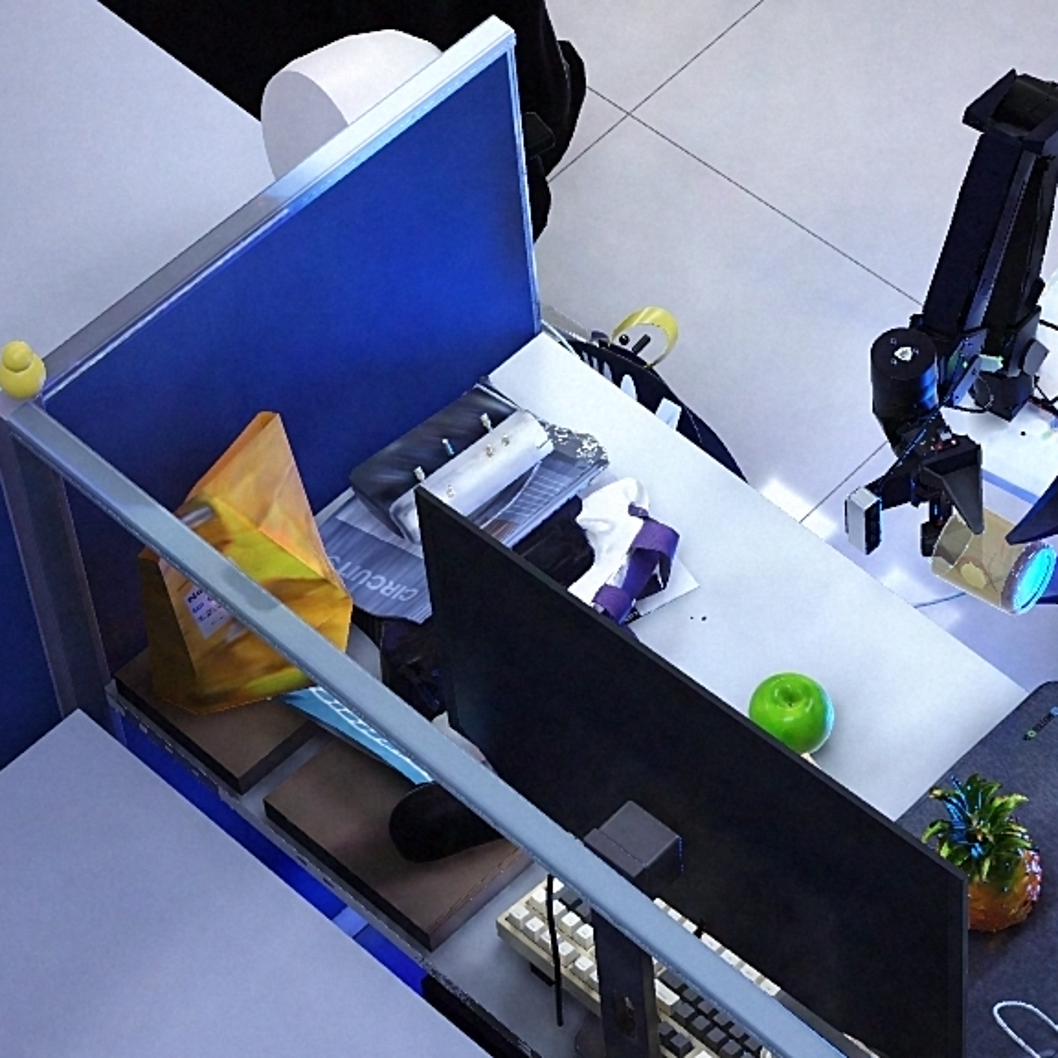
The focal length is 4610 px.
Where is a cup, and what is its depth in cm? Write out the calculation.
Pixel: (1007, 574)
Edge pixels: (942, 531), (1043, 587)
Apparent size = √((1043 - 942)² + (587 - 531)²) = 115 px
True size ≈ 11.2 cm
Depth = focal length · true size / apparent size = 4610 · 11.2 / 115 = 449.0 cm
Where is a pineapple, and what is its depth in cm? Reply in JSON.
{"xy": [1005, 882], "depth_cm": 416.6}
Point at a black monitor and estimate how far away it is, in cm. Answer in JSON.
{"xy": [632, 748], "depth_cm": 389.6}
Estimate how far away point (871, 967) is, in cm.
386.4
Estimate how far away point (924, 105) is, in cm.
588.2
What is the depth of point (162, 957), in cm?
428.3
